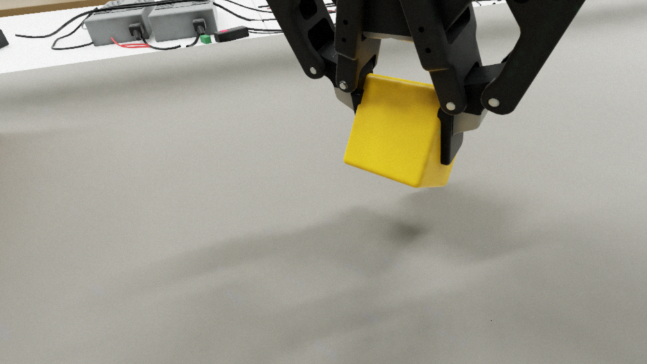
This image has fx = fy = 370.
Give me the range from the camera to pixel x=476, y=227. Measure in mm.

Approximately 232 millimetres.

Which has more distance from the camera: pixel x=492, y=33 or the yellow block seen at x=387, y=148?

Pixel x=492, y=33.

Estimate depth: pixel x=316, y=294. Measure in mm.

Approximately 200 millimetres.

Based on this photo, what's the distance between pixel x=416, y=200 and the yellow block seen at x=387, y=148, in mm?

Approximately 76 millimetres.

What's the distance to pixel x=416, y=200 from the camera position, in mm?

Approximately 258 millimetres.

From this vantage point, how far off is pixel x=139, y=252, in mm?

Approximately 237 millimetres.

